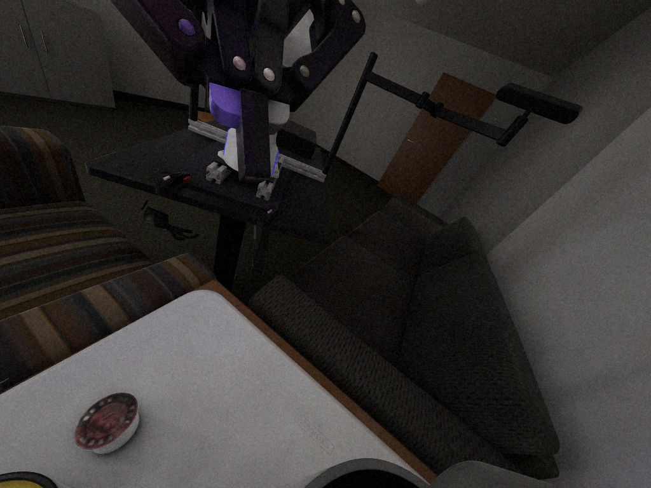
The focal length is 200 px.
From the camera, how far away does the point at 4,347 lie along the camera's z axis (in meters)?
0.28

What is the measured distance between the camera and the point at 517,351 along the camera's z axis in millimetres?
507

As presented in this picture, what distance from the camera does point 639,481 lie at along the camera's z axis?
1.162 ft

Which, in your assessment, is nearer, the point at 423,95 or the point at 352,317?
the point at 423,95

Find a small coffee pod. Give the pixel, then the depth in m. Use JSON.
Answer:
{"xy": [110, 427], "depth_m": 0.206}

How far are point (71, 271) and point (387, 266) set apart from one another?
1256 mm

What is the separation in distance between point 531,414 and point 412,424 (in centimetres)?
22.3

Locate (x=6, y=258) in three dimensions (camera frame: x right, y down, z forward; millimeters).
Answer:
(-798, 37, 509)

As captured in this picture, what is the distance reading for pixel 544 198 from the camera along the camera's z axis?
1.16 m

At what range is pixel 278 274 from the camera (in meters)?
1.42

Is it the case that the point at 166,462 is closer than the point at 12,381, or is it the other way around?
the point at 166,462

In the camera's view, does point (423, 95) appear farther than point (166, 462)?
Yes

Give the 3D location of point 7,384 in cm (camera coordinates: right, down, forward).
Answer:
(-41.7, 18.4, 26.7)

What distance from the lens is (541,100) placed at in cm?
47.2

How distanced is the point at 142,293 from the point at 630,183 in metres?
1.52

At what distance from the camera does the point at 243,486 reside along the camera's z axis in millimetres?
240

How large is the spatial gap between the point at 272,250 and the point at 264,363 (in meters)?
1.28

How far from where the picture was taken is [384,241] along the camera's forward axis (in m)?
1.43
